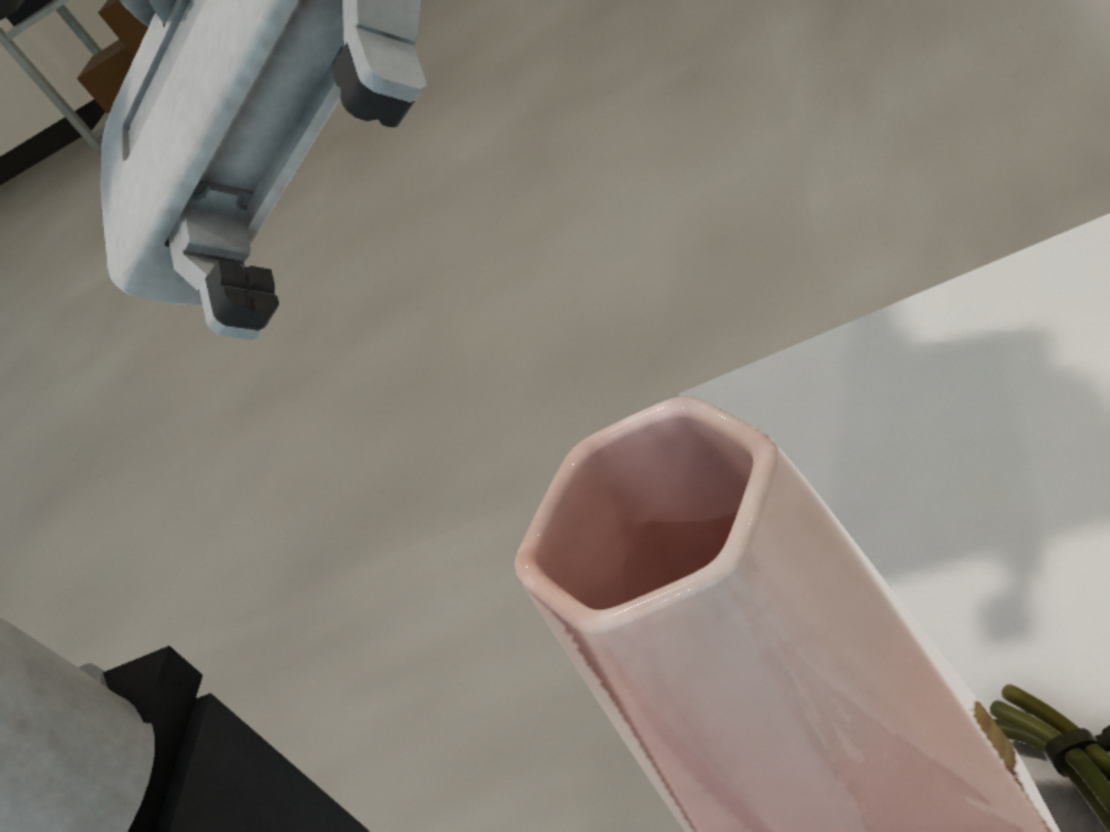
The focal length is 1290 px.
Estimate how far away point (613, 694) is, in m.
0.28
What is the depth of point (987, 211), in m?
1.88
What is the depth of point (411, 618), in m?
1.91
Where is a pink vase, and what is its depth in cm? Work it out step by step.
Position in the image: (745, 695)
Edge pixels: (644, 772), (887, 583)
Size in pixels = sqrt((887 - 644)^2 + (772 - 583)^2) = 308 px
Real size: about 7.1 cm
Depth = focal length * real size / size in pixels = 1290 * 7.1 / 308 = 29.7 cm
